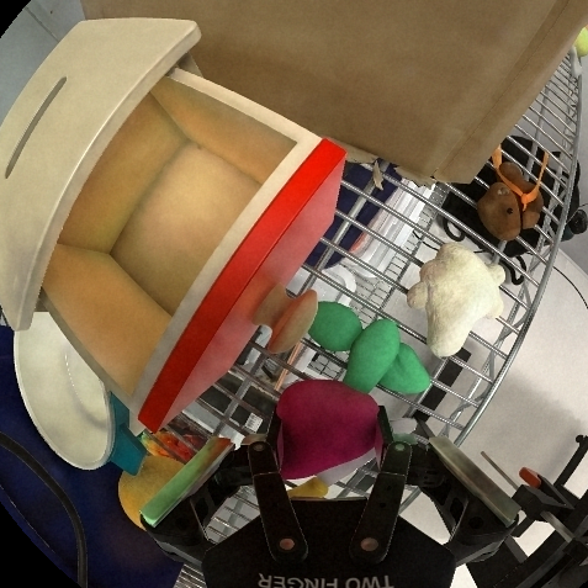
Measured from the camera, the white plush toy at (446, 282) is thirteen centimetres away.
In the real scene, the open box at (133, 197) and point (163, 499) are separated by seventeen centimetres, point to point.
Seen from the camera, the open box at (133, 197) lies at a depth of sixteen centimetres.
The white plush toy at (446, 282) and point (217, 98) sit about fourteen centimetres from each other.
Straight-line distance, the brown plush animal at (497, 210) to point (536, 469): one hundred forty-six centimetres.
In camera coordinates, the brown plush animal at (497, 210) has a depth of thirteen centimetres.
